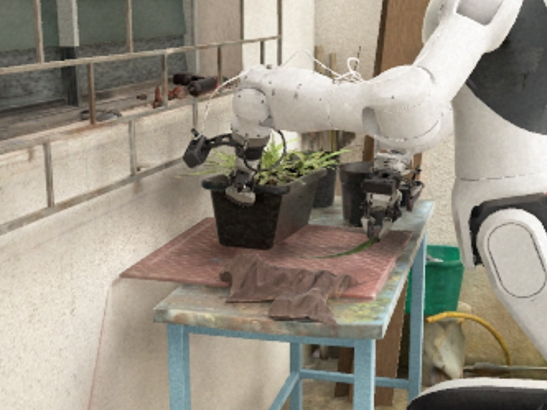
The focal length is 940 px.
Assess if the spot at pixel column 383, row 404 is at a larger distance from the camera than the spot at pixel column 356, row 196. True or false?
Answer: True.
Figure out whether the spot at pixel column 312, row 405 or the black rectangular planter at pixel column 279, row 223 is nearer the camera.
Answer: The black rectangular planter at pixel column 279, row 223.
What distance is the window grille at pixel column 149, row 170 from the camera at?
Answer: ~1.86 metres.
Which of the brown rag at pixel column 285, row 287 and the spot at pixel column 307, row 198 is at the front, depth-wise?
Answer: The brown rag at pixel column 285, row 287.
